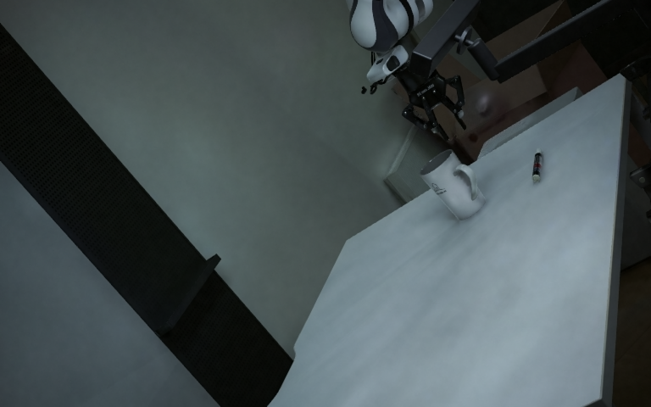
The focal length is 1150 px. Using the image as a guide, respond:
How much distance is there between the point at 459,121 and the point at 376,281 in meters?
0.381

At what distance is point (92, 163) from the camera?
2.678 m

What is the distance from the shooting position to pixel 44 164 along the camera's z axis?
2550 mm

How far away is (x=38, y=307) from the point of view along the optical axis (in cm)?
233.0

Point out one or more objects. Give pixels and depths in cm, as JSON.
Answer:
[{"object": "white mug", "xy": [448, 167], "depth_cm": 231.7}]

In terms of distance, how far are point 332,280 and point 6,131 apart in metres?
0.797

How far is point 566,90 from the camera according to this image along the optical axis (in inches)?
150.53

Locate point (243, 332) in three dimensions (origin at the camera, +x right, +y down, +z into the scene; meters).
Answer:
(-0.199, 0.315, 2.797)

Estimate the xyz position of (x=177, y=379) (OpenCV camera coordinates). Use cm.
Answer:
(-32.7, 38.9, 253.9)

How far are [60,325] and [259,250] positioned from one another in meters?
0.781

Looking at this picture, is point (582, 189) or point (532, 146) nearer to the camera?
point (582, 189)

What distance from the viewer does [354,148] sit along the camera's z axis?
3.716 metres

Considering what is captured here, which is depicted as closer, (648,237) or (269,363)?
(269,363)

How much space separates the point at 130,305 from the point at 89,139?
433mm

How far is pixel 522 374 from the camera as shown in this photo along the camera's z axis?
5.350 feet

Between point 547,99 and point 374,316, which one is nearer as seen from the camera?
point 374,316

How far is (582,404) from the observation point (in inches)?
57.22

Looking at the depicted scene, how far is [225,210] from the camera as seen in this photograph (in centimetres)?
299.7
